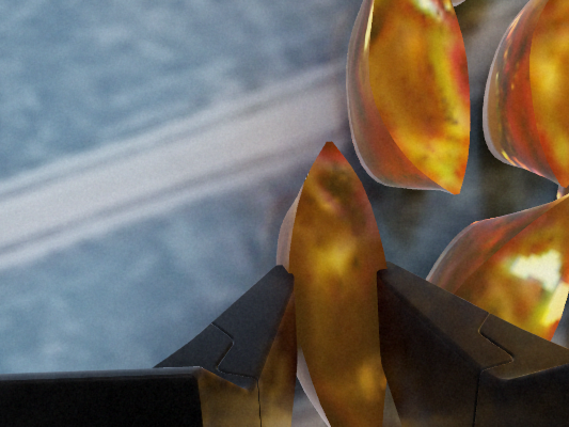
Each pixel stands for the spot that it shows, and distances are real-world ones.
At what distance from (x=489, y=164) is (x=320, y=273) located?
0.055 meters

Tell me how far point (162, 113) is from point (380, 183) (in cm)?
5.7

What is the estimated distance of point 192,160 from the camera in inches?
4.98

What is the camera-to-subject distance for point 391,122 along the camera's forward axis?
100 millimetres

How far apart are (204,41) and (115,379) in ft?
0.346

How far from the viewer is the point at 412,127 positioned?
0.326ft

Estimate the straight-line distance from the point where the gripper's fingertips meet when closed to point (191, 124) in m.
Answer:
0.053

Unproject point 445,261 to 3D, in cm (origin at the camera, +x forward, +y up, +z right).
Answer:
(11.7, -1.1, 3.7)

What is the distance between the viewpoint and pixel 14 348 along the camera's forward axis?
128mm

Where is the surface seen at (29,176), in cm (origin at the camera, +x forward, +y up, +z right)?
(12.8, 0.9, -6.4)

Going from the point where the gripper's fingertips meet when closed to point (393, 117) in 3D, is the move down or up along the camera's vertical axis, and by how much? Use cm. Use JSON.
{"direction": "up", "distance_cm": 3.5}

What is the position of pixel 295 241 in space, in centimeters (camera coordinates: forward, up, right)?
(10.0, -0.6, 0.2)

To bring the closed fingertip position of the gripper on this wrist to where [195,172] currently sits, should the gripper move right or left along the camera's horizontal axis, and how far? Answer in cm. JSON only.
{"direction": "left", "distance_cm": 3.3}

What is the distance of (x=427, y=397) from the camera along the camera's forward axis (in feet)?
0.253

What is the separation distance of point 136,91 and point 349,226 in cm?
6.6

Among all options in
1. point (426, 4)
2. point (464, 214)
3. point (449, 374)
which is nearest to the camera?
point (449, 374)

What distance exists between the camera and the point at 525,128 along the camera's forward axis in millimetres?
102

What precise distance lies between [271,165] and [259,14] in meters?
0.038

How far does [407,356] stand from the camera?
8.5 centimetres

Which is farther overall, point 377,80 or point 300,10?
point 300,10

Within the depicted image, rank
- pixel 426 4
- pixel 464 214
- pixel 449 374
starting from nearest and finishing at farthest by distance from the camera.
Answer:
1. pixel 449 374
2. pixel 426 4
3. pixel 464 214

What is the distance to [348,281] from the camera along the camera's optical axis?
100 millimetres

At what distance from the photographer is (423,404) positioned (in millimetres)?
79

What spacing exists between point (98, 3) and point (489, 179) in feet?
0.350

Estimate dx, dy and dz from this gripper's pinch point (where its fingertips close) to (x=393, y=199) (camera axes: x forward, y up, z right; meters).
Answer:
(0.012, 0.020, 0.016)

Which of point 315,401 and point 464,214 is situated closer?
point 315,401

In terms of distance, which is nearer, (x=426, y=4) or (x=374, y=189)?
(x=426, y=4)
